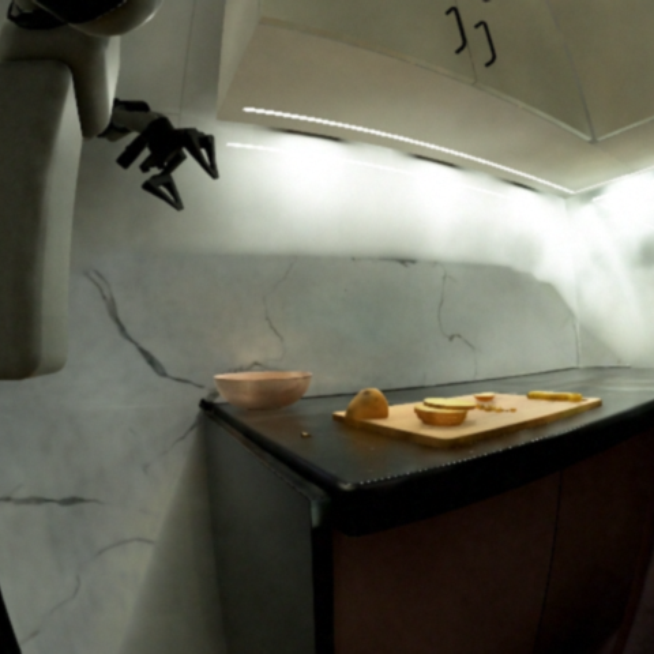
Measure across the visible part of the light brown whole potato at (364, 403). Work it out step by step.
Real size ≈ 5.2 cm
Edge pixels: (348, 403), (388, 403)
Apparent size = 388 - 348 = 40 px
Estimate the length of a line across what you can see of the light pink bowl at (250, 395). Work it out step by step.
Real size ≈ 14.7 cm
Edge pixels: (218, 391), (306, 391)
Apparent size = 306 - 218 = 88 px
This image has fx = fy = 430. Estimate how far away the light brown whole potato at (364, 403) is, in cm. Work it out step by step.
Depth = focal length · real size / apparent size = 430 · 5.2 / 40 = 55.9 cm
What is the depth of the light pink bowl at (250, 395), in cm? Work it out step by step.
Depth = focal length · real size / apparent size = 430 · 14.7 / 88 = 71.8 cm
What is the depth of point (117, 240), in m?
0.752
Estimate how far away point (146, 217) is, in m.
0.776
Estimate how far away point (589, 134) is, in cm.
84.3
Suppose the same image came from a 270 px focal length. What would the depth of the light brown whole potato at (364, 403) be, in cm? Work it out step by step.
Depth = focal length · real size / apparent size = 270 · 5.2 / 40 = 35.1 cm
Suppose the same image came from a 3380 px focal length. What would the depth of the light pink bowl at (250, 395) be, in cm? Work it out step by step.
Depth = focal length · real size / apparent size = 3380 · 14.7 / 88 = 564.6 cm
